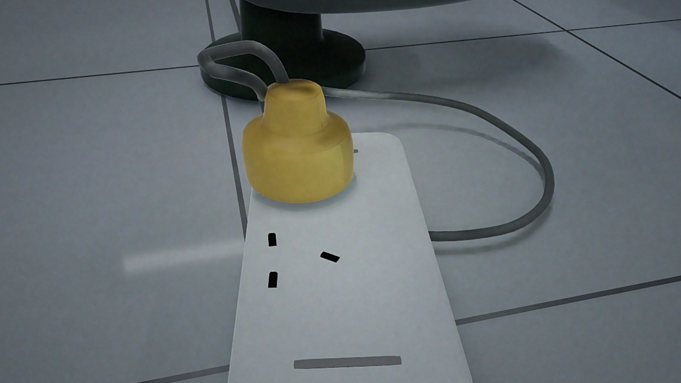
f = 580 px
The picture puts the surface at <360, 156> at a depth of 257 mm.
The depth of the yellow plug near <294, 116> is 211 mm.
The range from the camera to the surface at <352, 271> is 194 mm.
Between the surface at <352, 271> and the yellow plug near <294, 116>, the distance is 61 mm.
In this image, the depth of the surface at <283, 253> is roughly 202 mm.
The surface at <317, 320> lies at roughly 176 mm from the camera.
The surface at <257, 305> is at a depth of 182 mm.
The distance of the surface at <360, 156> from the surface at <317, 320> is about 99 mm.
